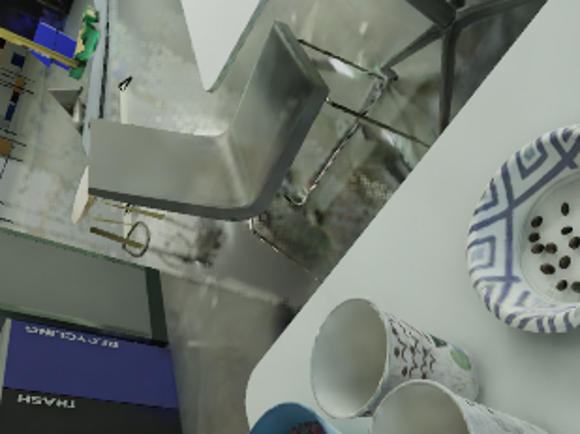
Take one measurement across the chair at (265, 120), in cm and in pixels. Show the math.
Physical size ≈ 55.6 cm
Edge pixels: (227, 221), (297, 37)
Size in pixels = sqrt((297 - 227)^2 + (221 - 37)^2) = 197 px
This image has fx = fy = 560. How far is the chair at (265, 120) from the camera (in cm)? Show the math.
Distance = focal length * physical size / size in pixels = 560 * 55.6 / 197 = 158.1 cm
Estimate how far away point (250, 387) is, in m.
0.72
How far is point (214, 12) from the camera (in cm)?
125.8
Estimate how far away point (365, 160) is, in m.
1.98
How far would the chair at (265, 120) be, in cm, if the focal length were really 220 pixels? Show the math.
Distance = focal length * physical size / size in pixels = 220 * 55.6 / 197 = 62.1 cm
